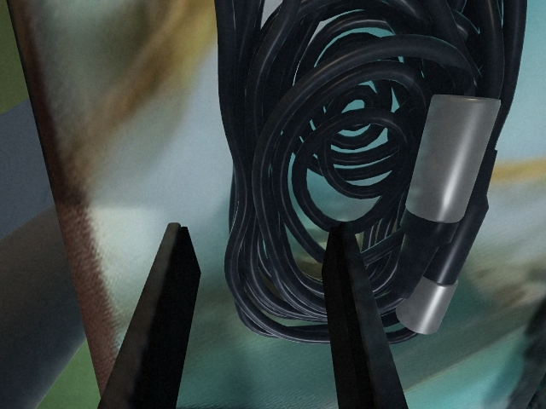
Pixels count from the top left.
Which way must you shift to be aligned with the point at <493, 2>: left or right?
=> right
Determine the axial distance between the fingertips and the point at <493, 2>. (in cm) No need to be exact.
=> 4
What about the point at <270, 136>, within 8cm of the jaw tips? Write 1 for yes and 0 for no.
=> 1
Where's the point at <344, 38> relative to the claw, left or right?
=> right
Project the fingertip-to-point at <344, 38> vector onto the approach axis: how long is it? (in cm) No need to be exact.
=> 6
